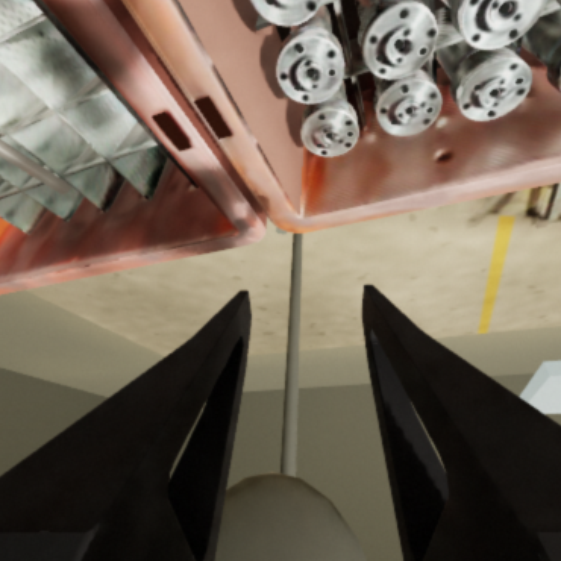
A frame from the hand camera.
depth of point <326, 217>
18.1 centimeters.
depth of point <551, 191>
126.6 centimeters.
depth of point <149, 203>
26.3 centimeters.
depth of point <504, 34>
10.6 centimeters.
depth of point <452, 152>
16.0 centimeters.
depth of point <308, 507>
86.9 centimeters.
